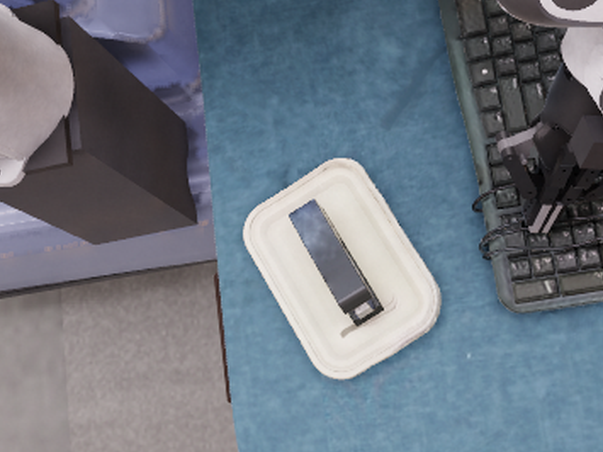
The spot at [201, 237] is how far from the white plastic tray at pixel [315, 323]?
=> 548mm
The black stapler at pixel [350, 291] is how far from the spot at [270, 432]?
=> 149mm
The spot at [43, 225] is how far from the spot at [557, 231]?
=> 756mm
The spot at [101, 180] is how far from the spot at [259, 323]?
=> 285mm
What is the distance between the camera and the spot at [471, 440]?
=> 859mm
